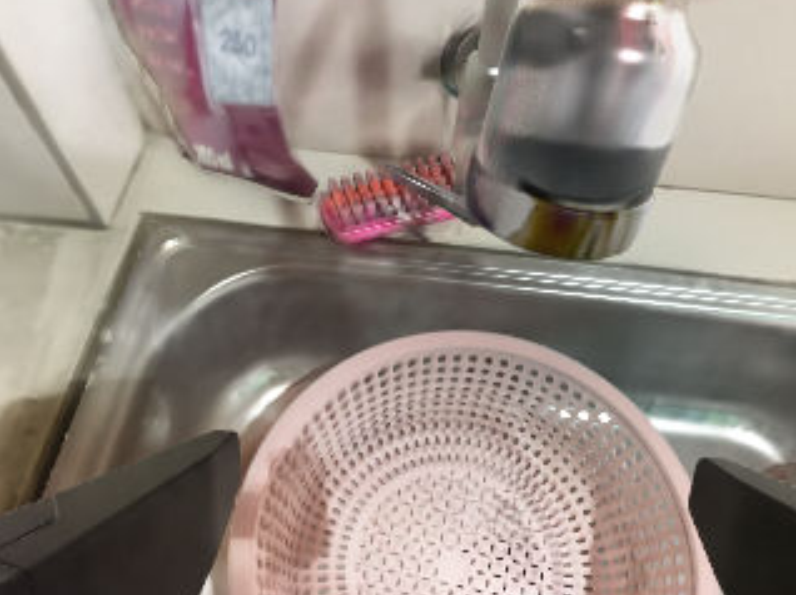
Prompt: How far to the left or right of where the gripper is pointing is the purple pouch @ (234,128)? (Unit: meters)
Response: left by 0.13

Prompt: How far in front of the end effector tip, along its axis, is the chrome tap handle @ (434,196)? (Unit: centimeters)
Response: 21

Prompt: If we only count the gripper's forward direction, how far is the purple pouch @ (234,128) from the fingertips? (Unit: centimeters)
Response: 33

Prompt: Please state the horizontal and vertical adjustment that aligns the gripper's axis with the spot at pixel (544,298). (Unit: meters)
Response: right by 0.08 / down by 0.04

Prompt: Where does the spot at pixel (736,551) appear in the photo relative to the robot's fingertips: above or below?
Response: below

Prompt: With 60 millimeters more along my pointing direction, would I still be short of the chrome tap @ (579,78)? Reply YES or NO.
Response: NO

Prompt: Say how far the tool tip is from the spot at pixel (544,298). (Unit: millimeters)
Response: 332

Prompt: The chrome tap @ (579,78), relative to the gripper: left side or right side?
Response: right

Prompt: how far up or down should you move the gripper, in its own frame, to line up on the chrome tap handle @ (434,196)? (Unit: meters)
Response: up by 0.03

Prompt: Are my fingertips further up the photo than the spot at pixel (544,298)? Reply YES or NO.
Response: NO

